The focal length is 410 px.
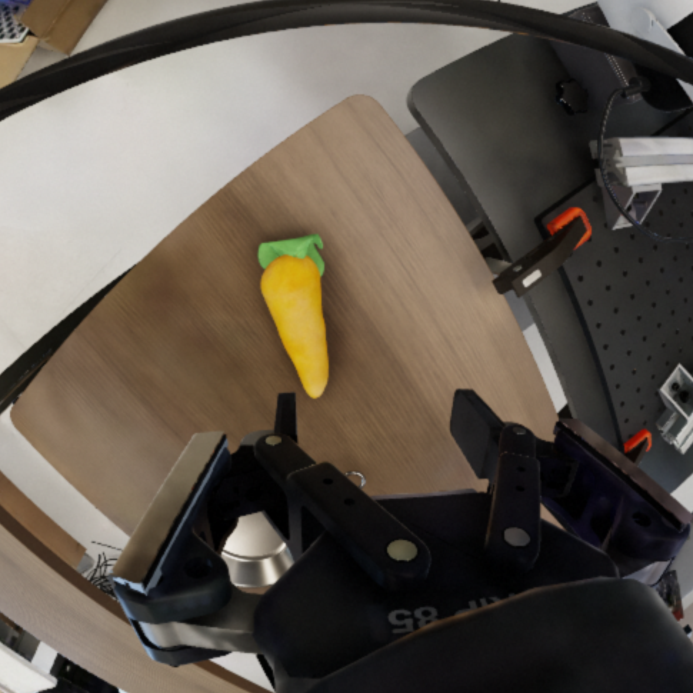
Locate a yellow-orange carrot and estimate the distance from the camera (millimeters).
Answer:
(306,323), 287 millimeters

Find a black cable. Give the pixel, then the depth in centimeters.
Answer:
(637,90), 18.4 centimeters

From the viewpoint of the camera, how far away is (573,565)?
0.239 feet

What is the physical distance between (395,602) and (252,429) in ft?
0.969

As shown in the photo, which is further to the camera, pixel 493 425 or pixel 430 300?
pixel 430 300

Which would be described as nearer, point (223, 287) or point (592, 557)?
point (592, 557)

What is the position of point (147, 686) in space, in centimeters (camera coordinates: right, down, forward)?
(-19.8, 34.5, 28.2)

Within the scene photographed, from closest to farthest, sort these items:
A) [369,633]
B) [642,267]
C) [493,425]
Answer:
[369,633] → [493,425] → [642,267]

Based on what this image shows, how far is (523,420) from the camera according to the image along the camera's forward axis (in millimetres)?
375

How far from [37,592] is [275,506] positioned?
29.6cm

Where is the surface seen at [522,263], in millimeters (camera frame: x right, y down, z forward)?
(133, -65, 292)

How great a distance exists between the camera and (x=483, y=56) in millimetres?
267

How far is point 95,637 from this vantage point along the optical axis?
250mm

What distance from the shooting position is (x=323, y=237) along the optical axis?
1.000 ft

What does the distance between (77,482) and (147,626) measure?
375 millimetres

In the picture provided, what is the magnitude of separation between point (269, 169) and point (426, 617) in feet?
0.966

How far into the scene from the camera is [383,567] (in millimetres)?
68

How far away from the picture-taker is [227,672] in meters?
0.293

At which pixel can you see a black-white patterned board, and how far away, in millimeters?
[12, 36], 554 millimeters

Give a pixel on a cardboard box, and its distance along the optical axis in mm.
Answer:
(83, 2), 626 mm

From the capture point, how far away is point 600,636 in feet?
0.104
